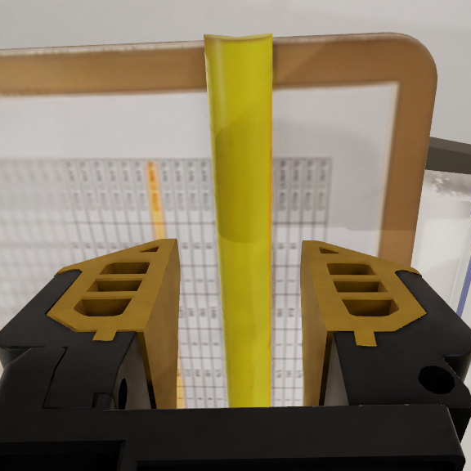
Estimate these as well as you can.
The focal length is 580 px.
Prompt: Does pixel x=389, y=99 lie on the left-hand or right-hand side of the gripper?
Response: Easy: right.

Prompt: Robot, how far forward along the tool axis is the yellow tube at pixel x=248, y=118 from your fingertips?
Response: 1.0 centimetres more.

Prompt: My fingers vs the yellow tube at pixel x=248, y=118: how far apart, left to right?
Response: For the yellow tube at pixel x=248, y=118: 0.2 centimetres right.

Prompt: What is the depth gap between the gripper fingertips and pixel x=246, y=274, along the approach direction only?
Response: Roughly 0.9 centimetres ahead of the tips.

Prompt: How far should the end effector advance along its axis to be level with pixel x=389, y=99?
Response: 1.4 centimetres more.

